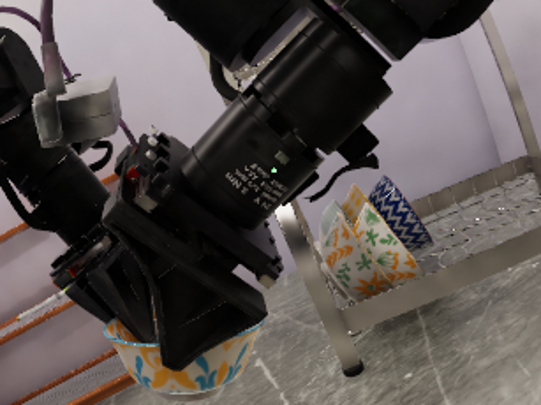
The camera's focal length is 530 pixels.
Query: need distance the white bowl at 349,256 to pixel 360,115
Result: around 305 mm
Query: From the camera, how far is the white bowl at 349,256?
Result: around 546 mm
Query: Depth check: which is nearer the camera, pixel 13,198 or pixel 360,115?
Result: pixel 360,115
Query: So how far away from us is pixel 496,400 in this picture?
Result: around 397 mm
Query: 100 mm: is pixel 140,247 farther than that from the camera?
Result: yep
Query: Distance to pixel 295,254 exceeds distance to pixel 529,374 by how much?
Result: around 115 mm
